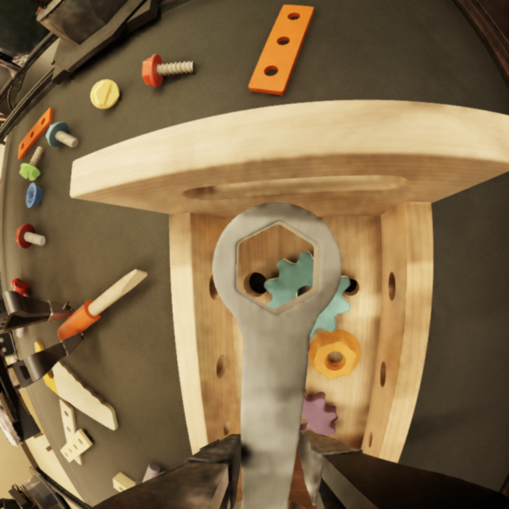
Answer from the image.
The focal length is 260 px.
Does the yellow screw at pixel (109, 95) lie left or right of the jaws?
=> Left
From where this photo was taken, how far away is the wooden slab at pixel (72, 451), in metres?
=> 0.26 m
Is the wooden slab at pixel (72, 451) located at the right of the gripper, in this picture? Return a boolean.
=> False
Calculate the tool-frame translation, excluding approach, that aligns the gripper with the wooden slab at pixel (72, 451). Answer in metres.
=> 0.30 m to the left, then 0.25 m down
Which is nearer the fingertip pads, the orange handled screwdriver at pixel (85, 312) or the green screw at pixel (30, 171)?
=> The orange handled screwdriver
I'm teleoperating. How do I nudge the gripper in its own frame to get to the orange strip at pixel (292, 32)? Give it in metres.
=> 0.03 m to the right, then 0.26 m up, then 0.08 m forward
